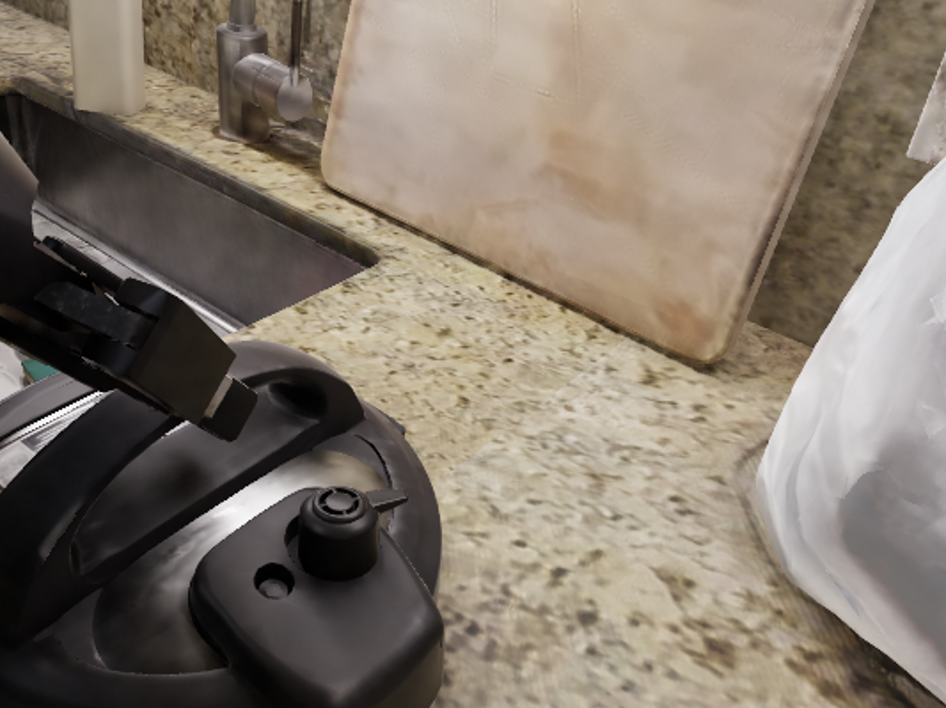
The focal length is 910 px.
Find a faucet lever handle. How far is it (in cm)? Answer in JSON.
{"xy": [274, 80], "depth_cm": 78.4}
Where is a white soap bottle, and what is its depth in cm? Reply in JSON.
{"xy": [96, 2], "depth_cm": 82.8}
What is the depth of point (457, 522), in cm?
45.4
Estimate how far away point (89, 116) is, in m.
0.884
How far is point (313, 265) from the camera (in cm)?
75.8
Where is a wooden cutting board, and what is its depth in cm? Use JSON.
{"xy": [543, 15], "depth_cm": 62.3}
